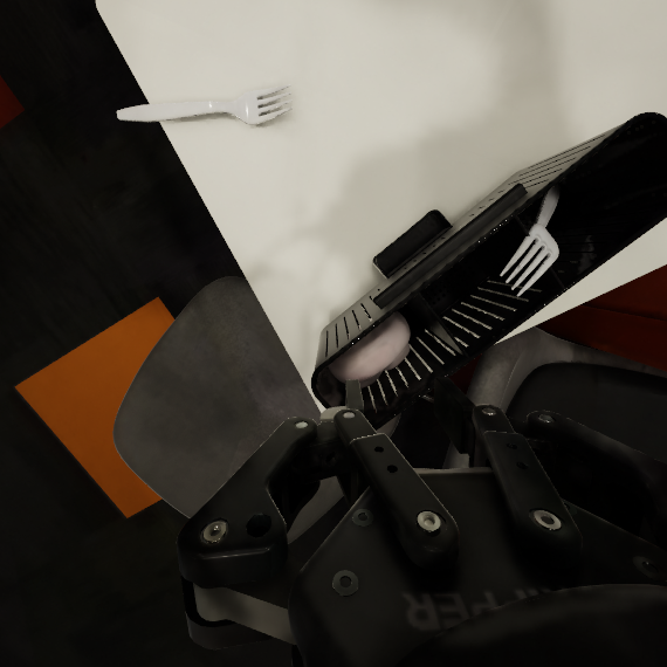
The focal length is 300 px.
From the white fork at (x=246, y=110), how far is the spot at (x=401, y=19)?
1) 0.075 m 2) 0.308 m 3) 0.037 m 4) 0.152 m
4
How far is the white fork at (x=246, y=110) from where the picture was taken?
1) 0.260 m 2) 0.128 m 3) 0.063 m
1
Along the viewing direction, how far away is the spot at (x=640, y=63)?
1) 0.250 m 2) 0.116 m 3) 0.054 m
1
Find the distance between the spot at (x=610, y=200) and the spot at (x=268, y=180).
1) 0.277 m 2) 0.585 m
1
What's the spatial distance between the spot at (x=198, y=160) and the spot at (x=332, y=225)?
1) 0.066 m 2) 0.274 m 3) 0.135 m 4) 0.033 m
3
